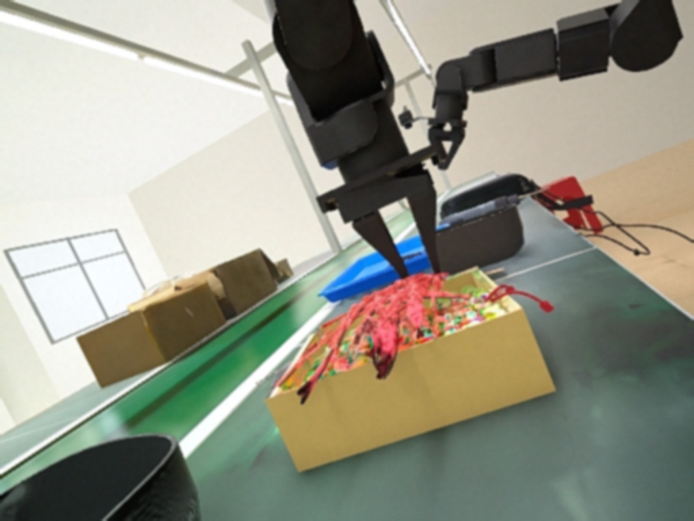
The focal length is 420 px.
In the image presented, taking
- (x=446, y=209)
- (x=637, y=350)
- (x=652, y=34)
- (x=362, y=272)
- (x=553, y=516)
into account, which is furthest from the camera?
(x=446, y=209)

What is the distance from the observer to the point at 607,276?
37.0cm

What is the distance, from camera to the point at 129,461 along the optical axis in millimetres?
273

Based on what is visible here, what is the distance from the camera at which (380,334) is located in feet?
0.81

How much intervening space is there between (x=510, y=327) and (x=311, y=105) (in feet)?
0.69

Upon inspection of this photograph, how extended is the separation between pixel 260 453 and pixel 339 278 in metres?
0.60

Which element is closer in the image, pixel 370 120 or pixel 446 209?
pixel 370 120

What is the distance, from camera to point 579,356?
10.45 inches

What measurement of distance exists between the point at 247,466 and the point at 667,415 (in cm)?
26.3

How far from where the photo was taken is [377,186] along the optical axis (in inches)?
12.29

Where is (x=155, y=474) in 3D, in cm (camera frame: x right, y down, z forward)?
(-9.3, 10.4, 20.5)

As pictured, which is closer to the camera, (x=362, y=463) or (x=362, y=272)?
(x=362, y=463)

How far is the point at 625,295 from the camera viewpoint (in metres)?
0.32

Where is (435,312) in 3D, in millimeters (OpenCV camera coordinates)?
(62, 37, 295)

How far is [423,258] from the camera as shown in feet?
2.38

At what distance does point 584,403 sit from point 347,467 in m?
0.14

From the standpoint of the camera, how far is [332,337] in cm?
29.4

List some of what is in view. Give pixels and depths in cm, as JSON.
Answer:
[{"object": "blue plastic tray", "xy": [377, 262], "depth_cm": 107.0}, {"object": "red ties", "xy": [351, 314], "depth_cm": 31.9}]
